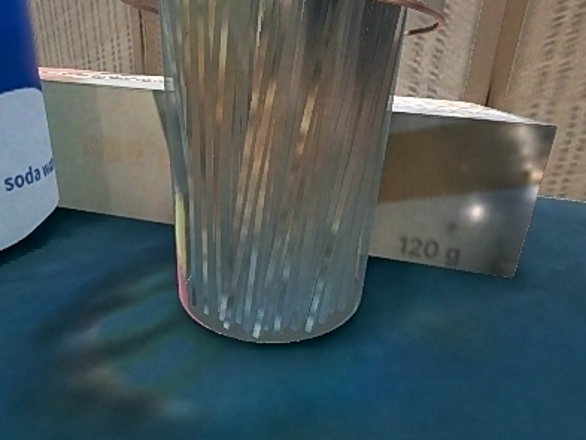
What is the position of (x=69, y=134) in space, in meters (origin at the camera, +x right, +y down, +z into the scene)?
(-0.072, -0.028, 0.120)

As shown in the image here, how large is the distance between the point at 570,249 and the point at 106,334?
0.14 metres

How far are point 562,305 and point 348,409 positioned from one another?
0.07 meters

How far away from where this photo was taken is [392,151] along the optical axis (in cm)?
9.7

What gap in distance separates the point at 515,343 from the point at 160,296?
7.9 centimetres

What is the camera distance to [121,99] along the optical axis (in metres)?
0.11

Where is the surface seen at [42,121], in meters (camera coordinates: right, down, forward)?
(-0.070, -0.028, 0.104)

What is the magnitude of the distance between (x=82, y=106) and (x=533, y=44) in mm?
648

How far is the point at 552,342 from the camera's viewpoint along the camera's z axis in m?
0.08

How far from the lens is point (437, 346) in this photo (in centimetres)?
7.5

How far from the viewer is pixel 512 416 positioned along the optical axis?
61 millimetres

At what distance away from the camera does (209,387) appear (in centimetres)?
6.4

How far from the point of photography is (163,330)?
76mm

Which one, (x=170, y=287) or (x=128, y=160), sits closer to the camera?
(x=170, y=287)

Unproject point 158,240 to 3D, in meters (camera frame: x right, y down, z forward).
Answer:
(-0.040, 0.006, 0.112)

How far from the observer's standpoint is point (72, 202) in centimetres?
12.9

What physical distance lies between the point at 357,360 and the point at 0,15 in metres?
0.11

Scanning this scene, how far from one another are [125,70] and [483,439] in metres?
0.73

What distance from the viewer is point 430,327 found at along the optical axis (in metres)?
0.08
